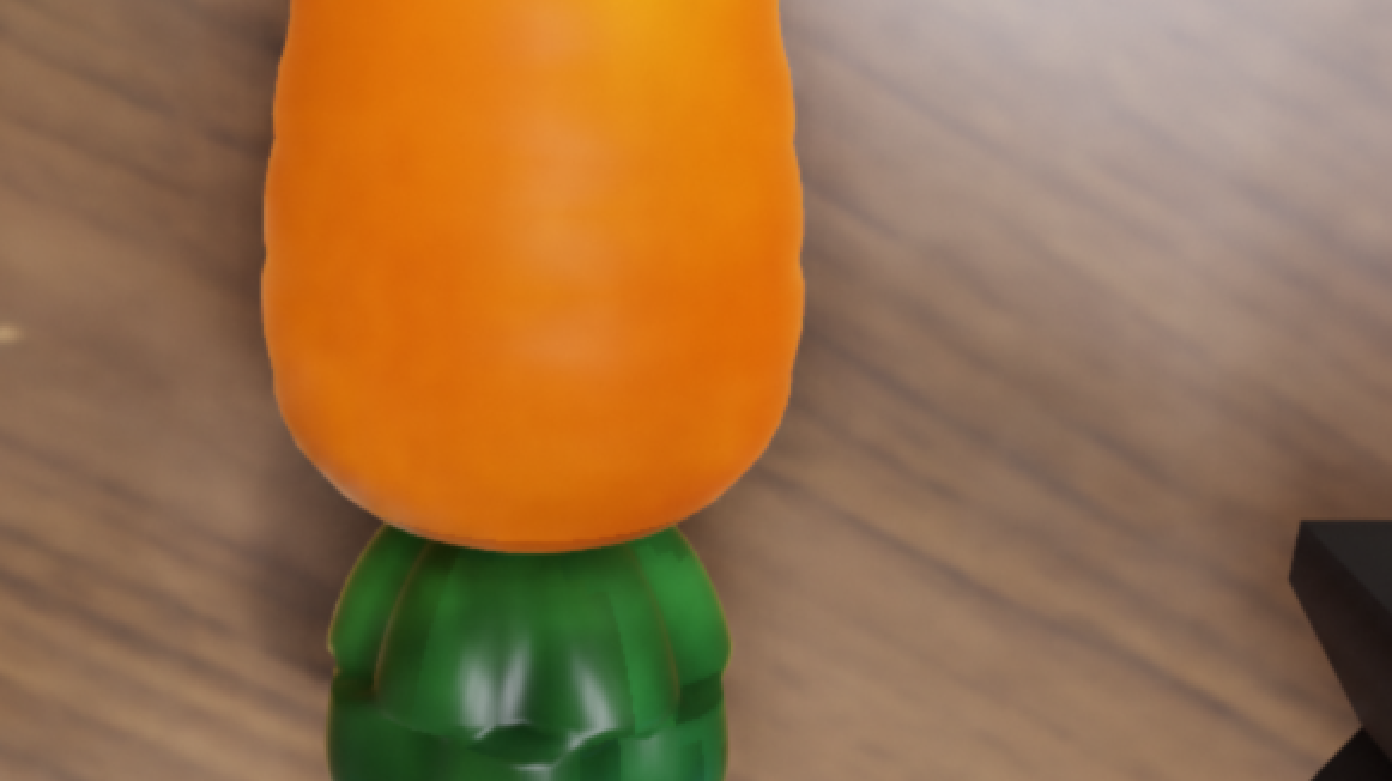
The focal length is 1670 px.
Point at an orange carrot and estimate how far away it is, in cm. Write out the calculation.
Position in the image: (521, 652)
Opposite edges: (261, 299), (802, 299)
Span in the image = 802 - 261 = 541 px
Actual span ≈ 3.8 cm
Depth = focal length × actual span / span in the image = 1670 × 3.8 / 541 = 11.7 cm
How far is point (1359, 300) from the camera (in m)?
0.144
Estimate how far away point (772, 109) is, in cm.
11.1
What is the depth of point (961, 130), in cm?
14.1
